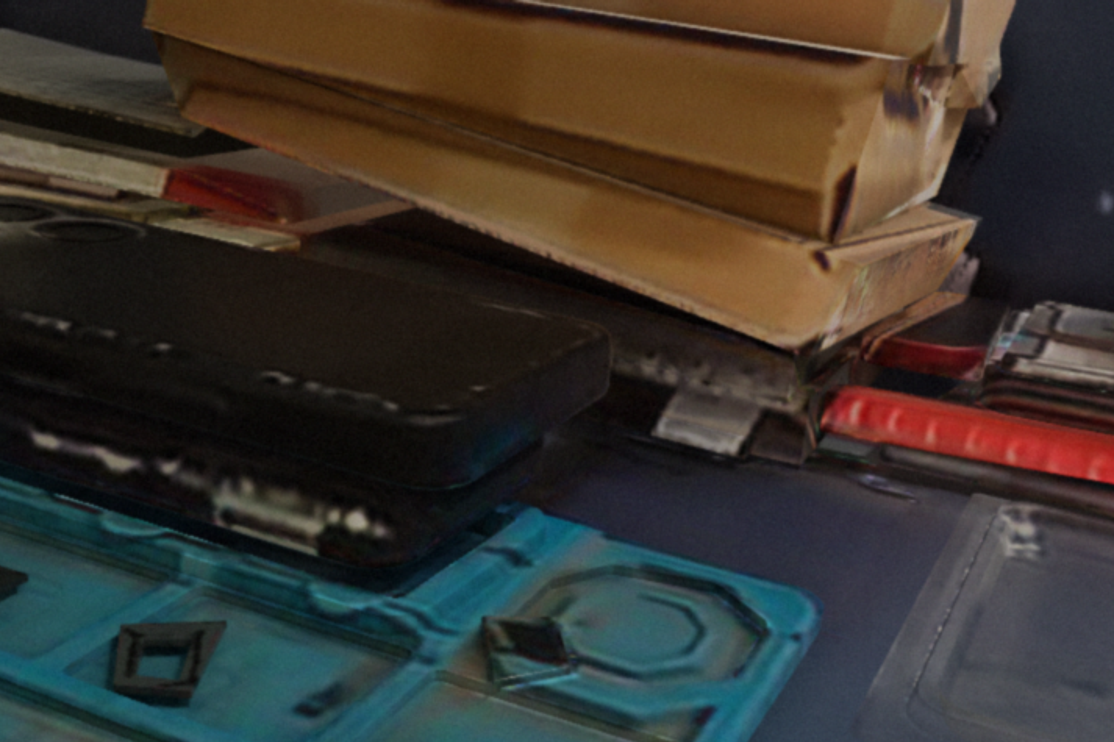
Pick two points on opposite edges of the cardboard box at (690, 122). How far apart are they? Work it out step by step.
Physical size ≈ 16.9 cm
Edge pixels: (225, 52), (948, 162)
Apparent size = √((948 - 225)² + (162 - 52)²) = 731 px
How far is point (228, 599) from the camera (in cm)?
19.0
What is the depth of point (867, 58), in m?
0.222
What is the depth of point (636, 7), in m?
0.247
